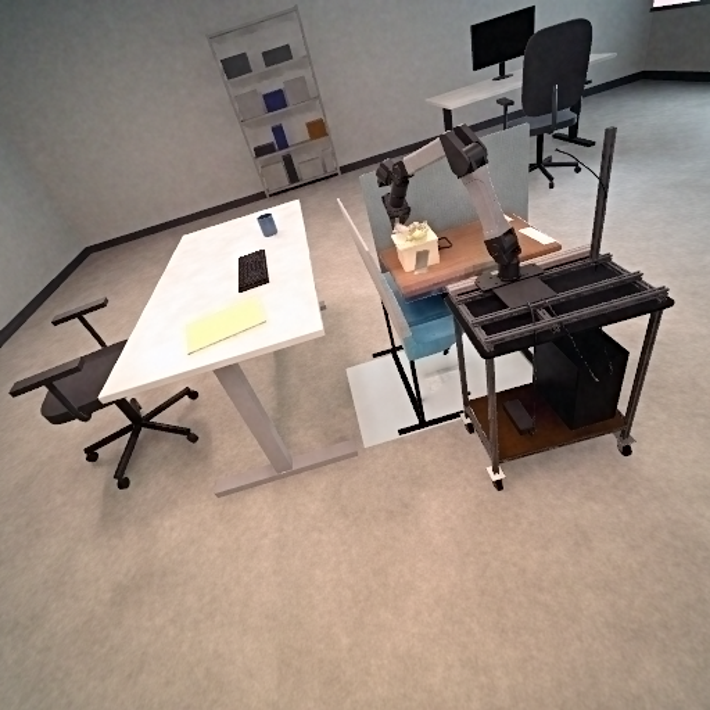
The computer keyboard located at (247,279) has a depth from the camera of 5ft.
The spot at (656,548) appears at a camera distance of 4ft.
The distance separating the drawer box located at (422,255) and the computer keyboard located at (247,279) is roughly 2ft.
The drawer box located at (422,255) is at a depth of 5ft.
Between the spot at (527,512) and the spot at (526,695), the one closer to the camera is the spot at (526,695).
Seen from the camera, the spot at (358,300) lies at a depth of 9ft.
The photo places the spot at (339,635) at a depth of 4ft.
